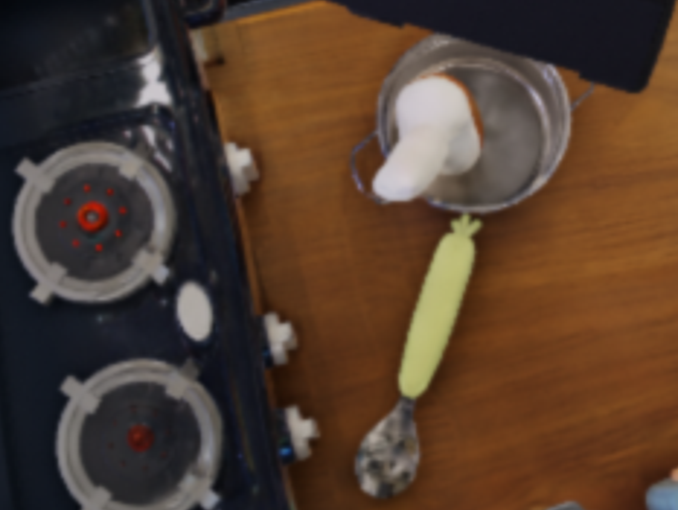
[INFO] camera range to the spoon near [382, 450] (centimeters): 54
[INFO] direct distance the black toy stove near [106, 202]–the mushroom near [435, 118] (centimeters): 17
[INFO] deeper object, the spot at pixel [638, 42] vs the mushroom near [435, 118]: mushroom near [435, 118]
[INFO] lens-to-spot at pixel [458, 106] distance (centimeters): 53
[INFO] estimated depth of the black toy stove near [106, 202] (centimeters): 53
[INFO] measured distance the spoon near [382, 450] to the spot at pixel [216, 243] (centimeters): 14
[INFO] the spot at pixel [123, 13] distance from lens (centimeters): 58
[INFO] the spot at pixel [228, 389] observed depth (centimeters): 51
